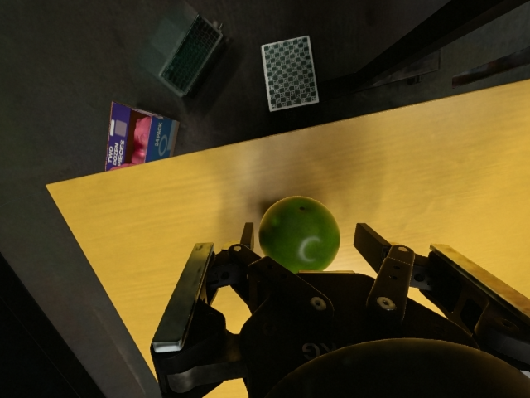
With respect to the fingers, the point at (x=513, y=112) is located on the right.
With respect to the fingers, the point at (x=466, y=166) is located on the right.
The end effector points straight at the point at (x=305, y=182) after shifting 0.6 cm to the right and 3.6 cm up.
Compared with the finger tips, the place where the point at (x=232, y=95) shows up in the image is higher.
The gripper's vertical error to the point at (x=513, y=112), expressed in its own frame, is 9.9 cm up.
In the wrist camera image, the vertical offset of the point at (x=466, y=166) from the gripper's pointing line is 5.2 cm up.
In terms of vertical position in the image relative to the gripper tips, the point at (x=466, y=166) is further up.
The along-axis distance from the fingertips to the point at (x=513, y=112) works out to 2.4 cm.
